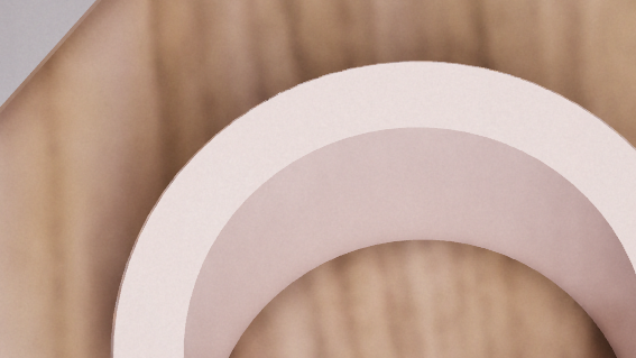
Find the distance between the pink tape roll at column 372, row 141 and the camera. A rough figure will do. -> about 0.60 m
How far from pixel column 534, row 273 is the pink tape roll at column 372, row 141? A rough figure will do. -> about 0.05 m
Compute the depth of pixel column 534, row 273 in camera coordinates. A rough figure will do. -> about 0.64 m
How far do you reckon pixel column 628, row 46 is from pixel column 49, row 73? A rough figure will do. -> about 0.08 m
